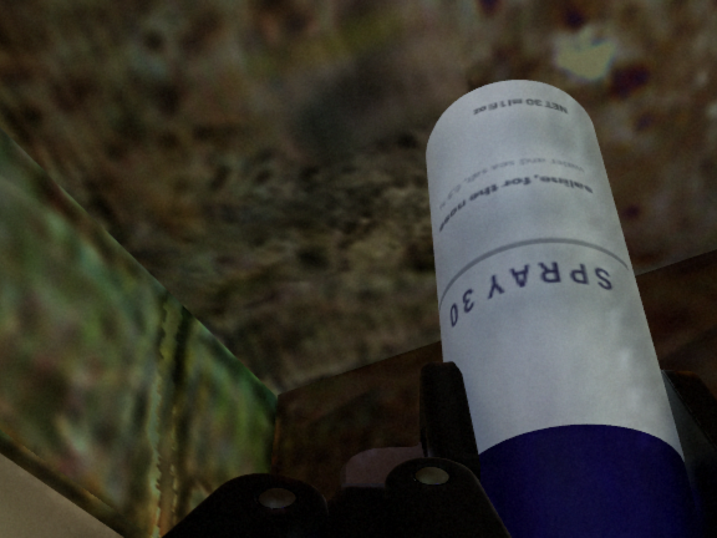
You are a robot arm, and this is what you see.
**Question:** Planning a pinch grasp: is the blue capped small bottle at (x=528, y=262) narrower than the 10mm finger gap? True or false?
**Answer:** false

**Question:** how far away is the blue capped small bottle at (x=528, y=262) from the camera in this shot
(in millimetres) Number only.
**Answer:** 161

